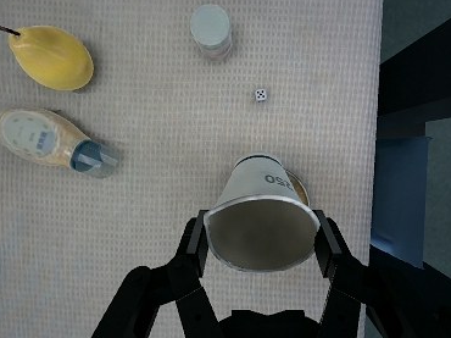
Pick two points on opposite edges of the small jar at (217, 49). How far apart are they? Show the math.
Real size ≈ 4.5 cm
Opposite edges: (203, 54), (232, 45)
Apparent size = √((232 − 203)² + (54 − 45)²) = 30 px
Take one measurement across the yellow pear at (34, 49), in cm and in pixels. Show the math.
Real size ≈ 6.2 cm
Opposite edges: (20, 64), (56, 28)
Apparent size = √((56 − 20)² + (64 − 28)²) = 51 px
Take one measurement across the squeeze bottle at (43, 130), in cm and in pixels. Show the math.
Real size ≈ 7.4 cm
Opposite edges: (29, 160), (53, 112)
Apparent size = √((53 − 29)² + (160 − 112)²) = 54 px
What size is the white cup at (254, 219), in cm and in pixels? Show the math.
Real size ≈ 7.8 cm
Opposite edges: (228, 180), (287, 269)
Apparent size = √((287 − 228)² + (269 − 180)²) = 107 px
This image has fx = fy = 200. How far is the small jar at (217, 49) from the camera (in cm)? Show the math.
Distance = focal length × real size ÷ apparent size = 200 × 4.5 ÷ 30 = 30.0 cm
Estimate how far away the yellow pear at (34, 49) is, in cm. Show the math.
Distance = focal length × real size ÷ apparent size = 200 × 6.2 ÷ 51 = 24.3 cm
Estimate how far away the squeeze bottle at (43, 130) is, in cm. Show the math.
Distance = focal length × real size ÷ apparent size = 200 × 7.4 ÷ 54 = 27.4 cm
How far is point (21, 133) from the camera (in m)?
0.277
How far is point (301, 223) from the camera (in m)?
0.156
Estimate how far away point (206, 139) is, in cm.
31.9
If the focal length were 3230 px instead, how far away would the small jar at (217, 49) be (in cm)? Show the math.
Distance = focal length × real size ÷ apparent size = 3230 × 4.5 ÷ 30 = 484.5 cm
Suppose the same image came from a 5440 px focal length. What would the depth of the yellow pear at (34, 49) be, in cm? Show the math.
Distance = focal length × real size ÷ apparent size = 5440 × 6.2 ÷ 51 = 661.3 cm
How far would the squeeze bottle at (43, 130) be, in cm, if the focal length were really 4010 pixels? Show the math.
Distance = focal length × real size ÷ apparent size = 4010 × 7.4 ÷ 54 = 549.5 cm
